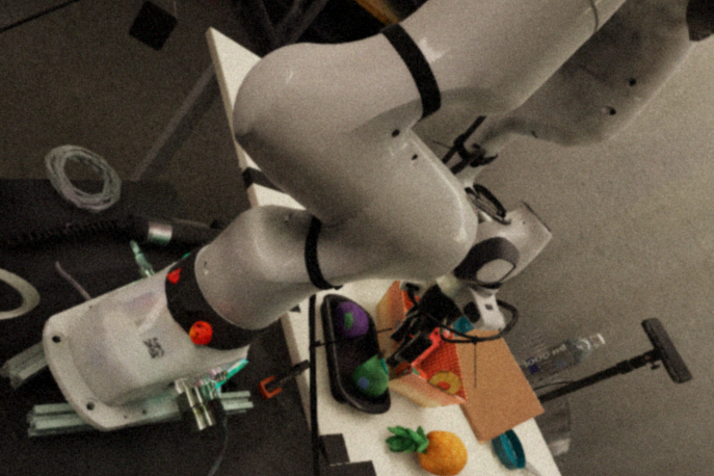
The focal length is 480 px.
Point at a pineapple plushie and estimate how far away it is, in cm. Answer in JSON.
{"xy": [450, 456], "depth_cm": 89.7}
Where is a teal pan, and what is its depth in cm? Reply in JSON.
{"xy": [510, 446], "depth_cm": 124.2}
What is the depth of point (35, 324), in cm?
55.1
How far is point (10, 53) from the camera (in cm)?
179.9
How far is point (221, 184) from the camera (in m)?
2.282
